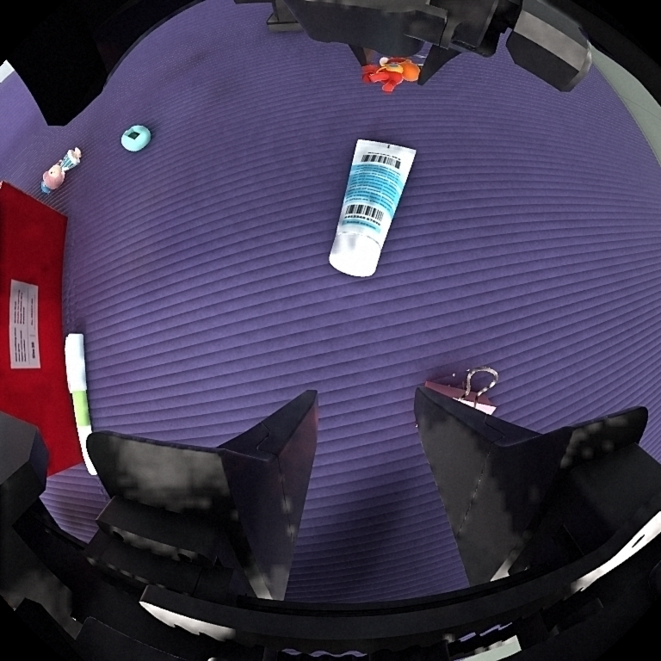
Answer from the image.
Question: Hey, which is nearer the camera, the red animal key ring at (402, 66) or the teal pencil sharpener at (133, 142)? Tell me briefly.
Answer: the red animal key ring

Question: How far do you reckon the teal pencil sharpener at (133, 142) is from the red animal key ring at (402, 66)? Tell me briefly.
Answer: Straight line: 26 centimetres.

Question: How far into the scene is the surface at (546, 230), counting from the camera? Tell me briefly.
Answer: 21 centimetres from the camera.

Question: Where along the depth axis is the surface at (56, 284), counting from the camera? Answer in a sentence.
Answer: I'd estimate 21 centimetres.

Question: Work out how far the surface at (454, 363) is from the surface at (163, 207). Answer in a sentence.
Answer: It's about 28 centimetres.

Question: Between the surface at (485, 362) and the surface at (546, 230), how far is it? Tell me briefly.
Answer: approx 14 centimetres

Question: How far is the surface at (227, 78) to the surface at (56, 284)? Tell me briefly.
Answer: Estimated: 29 centimetres.

